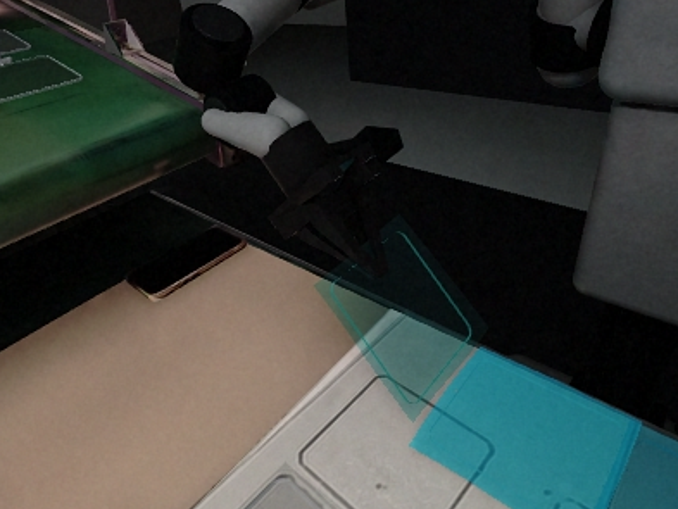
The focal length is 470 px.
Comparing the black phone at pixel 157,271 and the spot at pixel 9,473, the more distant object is the black phone at pixel 157,271.
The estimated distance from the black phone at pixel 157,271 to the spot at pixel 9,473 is 27.1cm.
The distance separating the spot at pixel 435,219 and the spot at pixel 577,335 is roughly 76.1cm.
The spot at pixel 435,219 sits 207.2cm from the camera.
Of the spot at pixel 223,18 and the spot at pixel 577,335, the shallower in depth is the spot at pixel 223,18.
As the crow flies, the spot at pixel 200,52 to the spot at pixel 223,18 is 4.1cm.
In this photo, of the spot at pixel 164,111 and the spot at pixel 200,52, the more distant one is the spot at pixel 164,111.
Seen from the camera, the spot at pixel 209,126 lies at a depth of 40.0cm.
